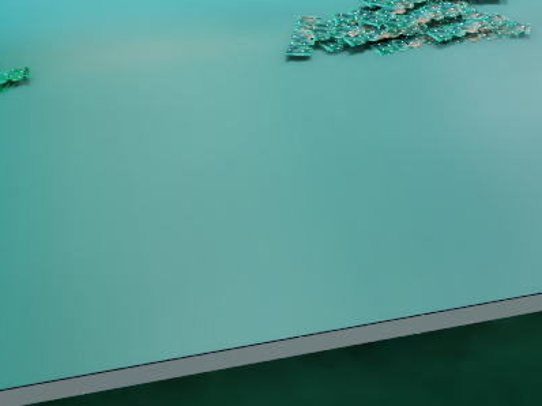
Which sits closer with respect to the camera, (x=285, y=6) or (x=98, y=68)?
(x=98, y=68)

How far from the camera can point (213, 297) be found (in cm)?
97.0

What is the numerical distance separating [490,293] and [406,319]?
0.280 ft

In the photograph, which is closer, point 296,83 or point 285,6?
point 296,83

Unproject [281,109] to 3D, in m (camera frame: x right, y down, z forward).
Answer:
(0.013, -0.116, 1.242)

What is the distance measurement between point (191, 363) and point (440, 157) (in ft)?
1.30

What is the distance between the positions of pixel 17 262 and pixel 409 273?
0.40 m

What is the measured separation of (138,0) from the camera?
1527 millimetres

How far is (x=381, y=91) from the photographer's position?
4.142ft

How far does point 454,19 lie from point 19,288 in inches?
28.75

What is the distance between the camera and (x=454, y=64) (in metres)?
1.31

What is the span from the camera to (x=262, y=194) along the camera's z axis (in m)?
1.10

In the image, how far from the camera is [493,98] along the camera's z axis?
123.3 cm

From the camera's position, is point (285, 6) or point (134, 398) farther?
point (134, 398)

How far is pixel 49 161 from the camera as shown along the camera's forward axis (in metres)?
1.18

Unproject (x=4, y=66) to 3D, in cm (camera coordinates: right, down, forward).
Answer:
(-36.6, -18.8, 138.0)

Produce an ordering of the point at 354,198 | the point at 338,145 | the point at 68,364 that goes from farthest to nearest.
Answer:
1. the point at 338,145
2. the point at 354,198
3. the point at 68,364

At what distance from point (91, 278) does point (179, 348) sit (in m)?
0.14

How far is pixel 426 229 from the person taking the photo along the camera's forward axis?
103.4 cm

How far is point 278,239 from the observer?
103.6 centimetres

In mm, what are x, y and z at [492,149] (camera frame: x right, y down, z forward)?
(253, -61, 1144)

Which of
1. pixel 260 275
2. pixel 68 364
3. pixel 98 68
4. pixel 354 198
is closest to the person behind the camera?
pixel 68 364

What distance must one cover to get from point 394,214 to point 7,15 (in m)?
0.76
